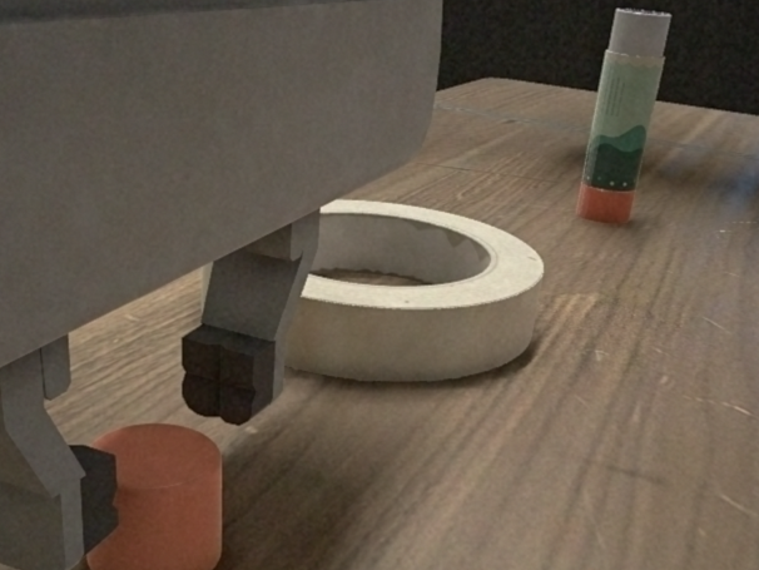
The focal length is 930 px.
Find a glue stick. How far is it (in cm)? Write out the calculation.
Location: (621, 140)
Edges: (601, 222), (643, 11)
Size in pixels = √((643 − 601)² + (222 − 11)²) = 215 px
Real size ≈ 9.5 cm
Distance = focal length × real size / size in pixels = 930 × 9.5 / 215 = 41.1 cm
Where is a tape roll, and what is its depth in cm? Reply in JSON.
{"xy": [340, 322], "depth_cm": 26.4}
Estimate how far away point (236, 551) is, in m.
0.19
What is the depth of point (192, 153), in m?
0.13
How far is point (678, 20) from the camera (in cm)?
182.8
